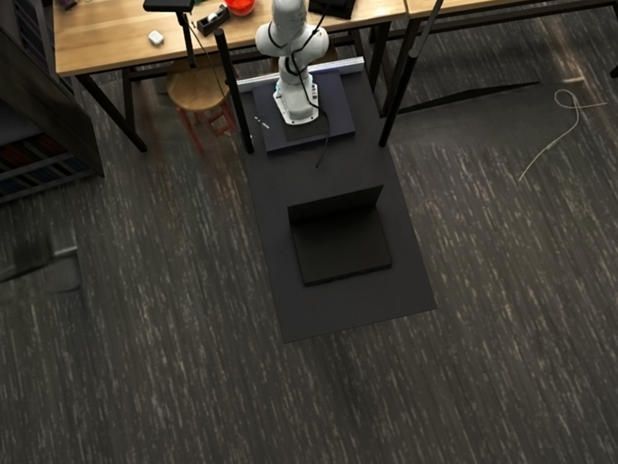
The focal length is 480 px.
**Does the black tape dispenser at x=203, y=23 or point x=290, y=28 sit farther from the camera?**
The black tape dispenser at x=203, y=23

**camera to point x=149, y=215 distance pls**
Approx. 2.87m

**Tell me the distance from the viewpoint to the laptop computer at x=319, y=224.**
Approx. 1.90m

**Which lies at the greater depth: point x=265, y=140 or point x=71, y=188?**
Point x=71, y=188

